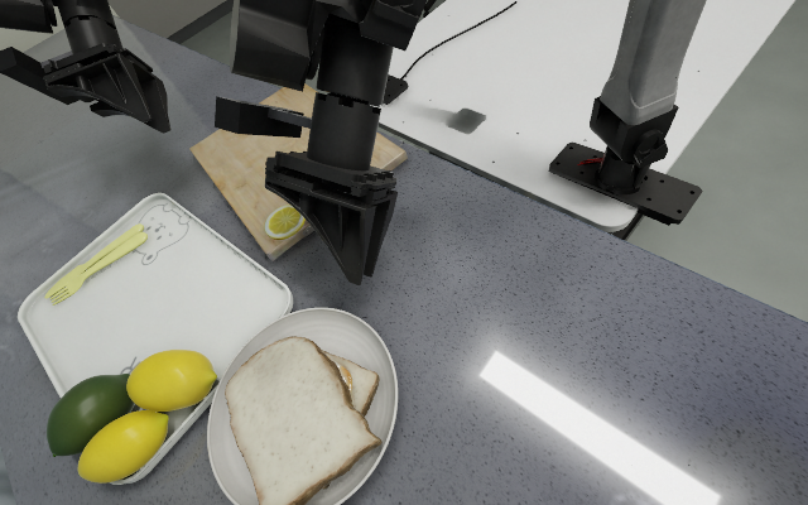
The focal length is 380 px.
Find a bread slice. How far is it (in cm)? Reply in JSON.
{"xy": [294, 439], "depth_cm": 33.0}
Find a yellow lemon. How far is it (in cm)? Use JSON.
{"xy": [140, 429], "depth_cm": 36.3}
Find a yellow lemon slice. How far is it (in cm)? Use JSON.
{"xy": [280, 221], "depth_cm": 51.0}
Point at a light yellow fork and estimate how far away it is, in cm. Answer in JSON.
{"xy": [143, 237], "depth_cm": 57.0}
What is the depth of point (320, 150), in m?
0.312
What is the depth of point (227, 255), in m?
0.522
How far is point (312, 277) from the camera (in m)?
0.477
